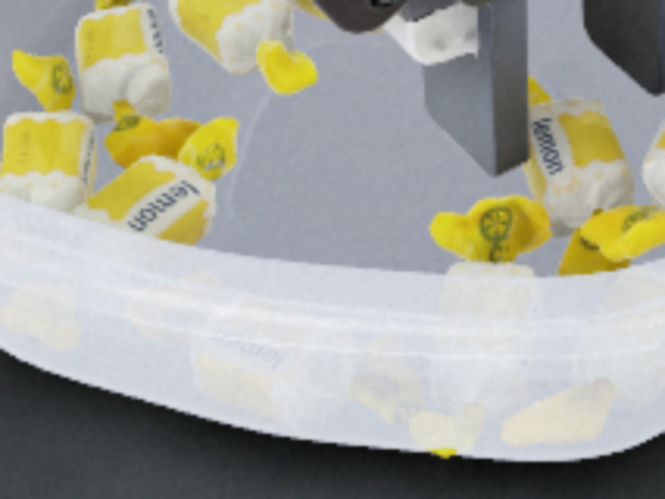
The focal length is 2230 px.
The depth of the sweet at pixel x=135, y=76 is 37.8 centimetres.
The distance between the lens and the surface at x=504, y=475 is 32.9 centimetres.
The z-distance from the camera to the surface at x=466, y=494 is 32.7 centimetres.
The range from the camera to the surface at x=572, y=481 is 32.7 centimetres.
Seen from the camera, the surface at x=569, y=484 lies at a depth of 32.7 centimetres.
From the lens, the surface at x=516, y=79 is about 33.9 centimetres away.
